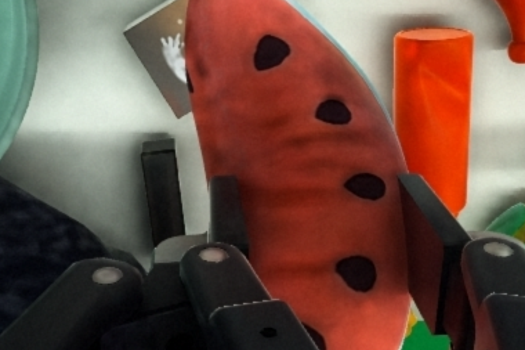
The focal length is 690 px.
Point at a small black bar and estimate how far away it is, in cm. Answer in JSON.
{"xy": [169, 201], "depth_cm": 33.8}
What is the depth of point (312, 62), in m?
0.171
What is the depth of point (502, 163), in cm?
36.6
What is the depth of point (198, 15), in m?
0.181
